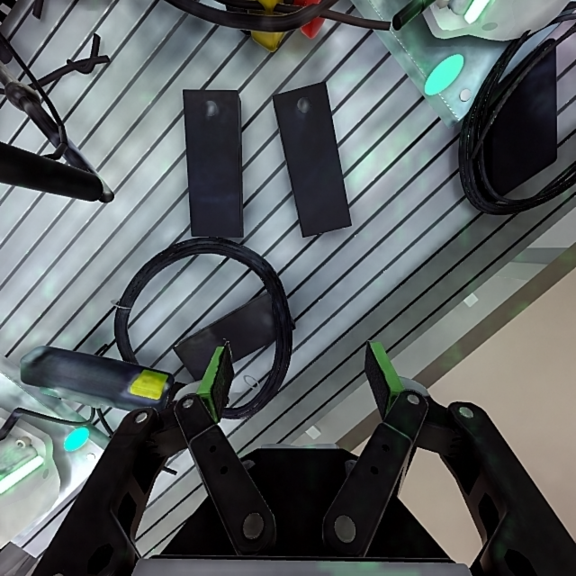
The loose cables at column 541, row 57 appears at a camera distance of 21 centimeters.
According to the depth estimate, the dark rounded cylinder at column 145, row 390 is 27 centimeters from the camera.
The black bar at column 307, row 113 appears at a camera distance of 26 centimeters.
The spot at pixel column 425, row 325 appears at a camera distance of 32 centimeters.
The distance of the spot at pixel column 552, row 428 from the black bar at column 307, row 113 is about 34 centimeters.
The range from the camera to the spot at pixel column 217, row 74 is 27 centimeters.
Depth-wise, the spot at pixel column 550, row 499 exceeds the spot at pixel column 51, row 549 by 12 centimeters.
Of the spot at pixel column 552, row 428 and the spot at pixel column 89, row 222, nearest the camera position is the spot at pixel column 552, row 428.
